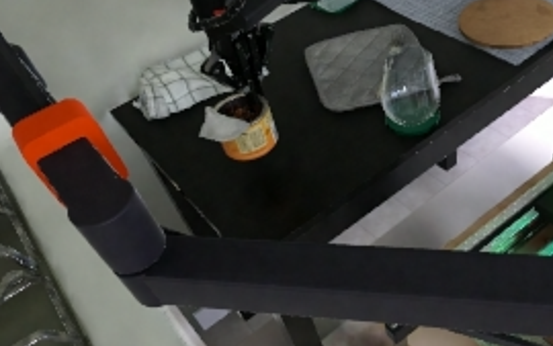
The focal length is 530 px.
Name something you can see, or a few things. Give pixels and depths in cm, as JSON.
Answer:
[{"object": "round wooden board", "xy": [496, 15], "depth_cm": 99.7}, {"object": "grey pot holder", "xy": [341, 80], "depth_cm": 96.4}, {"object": "orange open can", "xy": [234, 140], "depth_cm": 79.0}, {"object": "glass cup", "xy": [416, 99], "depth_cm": 79.1}]

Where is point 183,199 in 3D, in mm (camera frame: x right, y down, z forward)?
(-193, 63, 1197)

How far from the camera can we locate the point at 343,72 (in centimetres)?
97.9

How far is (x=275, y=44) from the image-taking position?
3.685 ft

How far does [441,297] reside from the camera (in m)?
0.159

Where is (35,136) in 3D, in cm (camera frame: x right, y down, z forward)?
(-8.3, -1.2, 20.6)

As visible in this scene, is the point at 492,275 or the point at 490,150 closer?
the point at 492,275

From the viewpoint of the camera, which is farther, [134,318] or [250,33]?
[250,33]

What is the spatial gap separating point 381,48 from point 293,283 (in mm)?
891

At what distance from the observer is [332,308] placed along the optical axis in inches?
7.03

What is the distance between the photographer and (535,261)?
0.158 meters

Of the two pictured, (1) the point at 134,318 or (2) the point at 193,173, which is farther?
(2) the point at 193,173

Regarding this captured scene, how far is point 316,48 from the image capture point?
1053 mm

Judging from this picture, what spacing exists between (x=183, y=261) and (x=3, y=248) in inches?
17.21

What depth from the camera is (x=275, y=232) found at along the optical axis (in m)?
0.762

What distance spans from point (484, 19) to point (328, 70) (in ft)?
1.026

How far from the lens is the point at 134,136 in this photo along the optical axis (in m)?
1.007

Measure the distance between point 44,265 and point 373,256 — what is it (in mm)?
498
